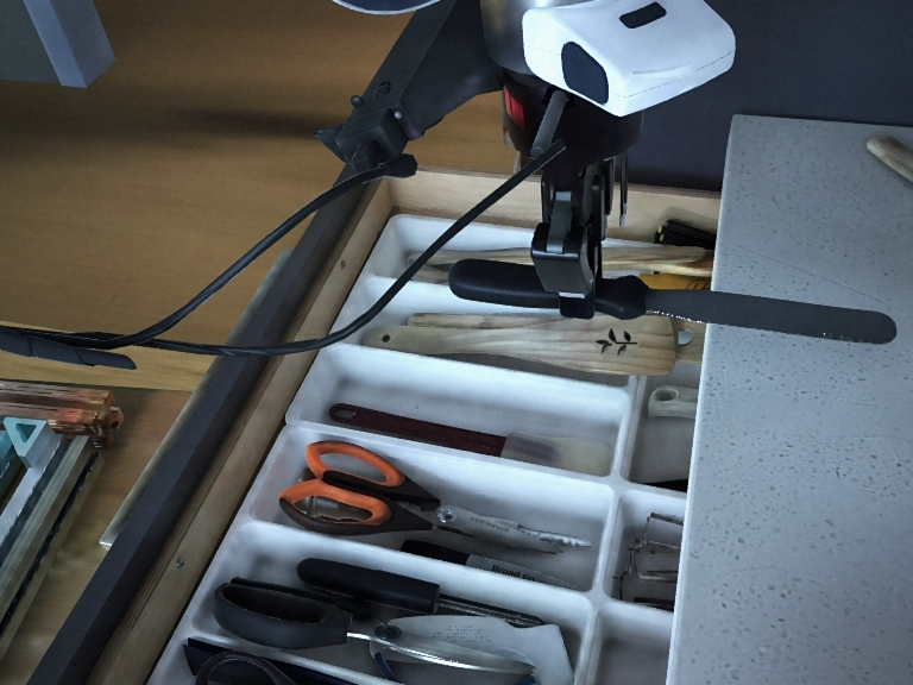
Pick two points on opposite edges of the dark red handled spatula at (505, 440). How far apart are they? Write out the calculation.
Actual span ≈ 25.0 cm
Endpoints: (330, 408), (608, 460)
Span in pixels = √((608 - 330)² + (460 - 408)²) = 283 px
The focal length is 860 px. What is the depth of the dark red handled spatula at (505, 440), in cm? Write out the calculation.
Depth = focal length × actual span / span in pixels = 860 × 25.0 / 283 = 76.0 cm
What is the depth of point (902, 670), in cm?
43.3
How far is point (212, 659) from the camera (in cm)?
57.2
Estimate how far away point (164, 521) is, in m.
0.60
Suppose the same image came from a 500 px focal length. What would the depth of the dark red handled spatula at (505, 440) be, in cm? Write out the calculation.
Depth = focal length × actual span / span in pixels = 500 × 25.0 / 283 = 44.2 cm
